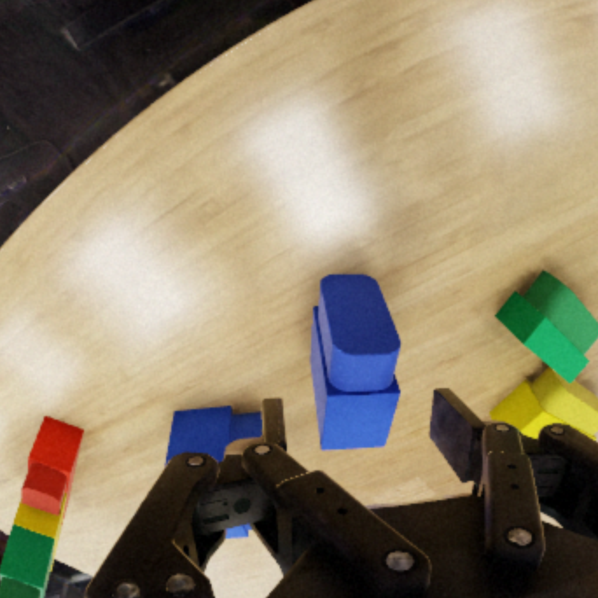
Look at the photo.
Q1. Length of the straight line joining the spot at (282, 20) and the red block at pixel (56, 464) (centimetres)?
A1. About 28.1 centimetres.

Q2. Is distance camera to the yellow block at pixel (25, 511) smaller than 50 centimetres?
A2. Yes.

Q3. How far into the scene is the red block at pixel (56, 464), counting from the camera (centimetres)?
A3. About 23.3 centimetres.

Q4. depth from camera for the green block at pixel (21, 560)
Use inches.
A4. About 7.6 inches.

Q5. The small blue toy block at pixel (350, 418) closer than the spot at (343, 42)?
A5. No.

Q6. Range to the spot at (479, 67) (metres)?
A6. About 0.154 metres.

